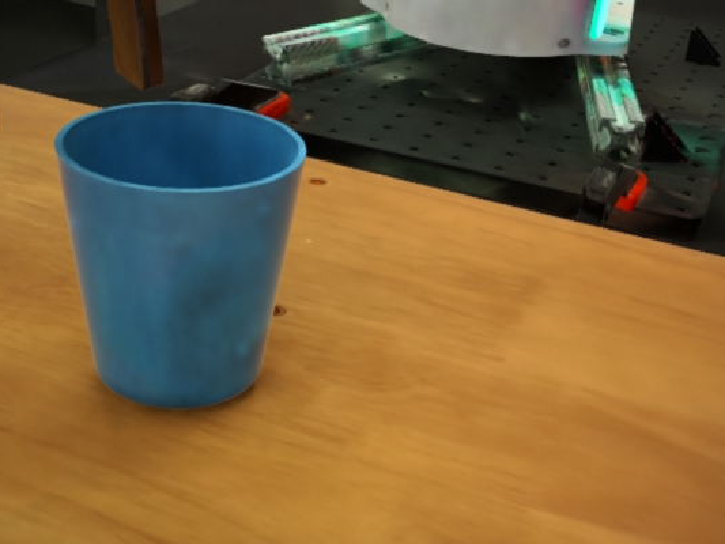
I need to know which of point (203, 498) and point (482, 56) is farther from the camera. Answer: Point (482, 56).
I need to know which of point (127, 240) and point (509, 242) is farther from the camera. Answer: Point (509, 242).
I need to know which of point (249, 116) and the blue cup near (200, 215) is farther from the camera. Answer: Point (249, 116).
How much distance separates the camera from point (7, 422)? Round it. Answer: Around 37 cm.
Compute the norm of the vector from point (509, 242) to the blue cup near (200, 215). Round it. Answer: Around 21 cm.
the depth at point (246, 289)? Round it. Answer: Around 36 cm.
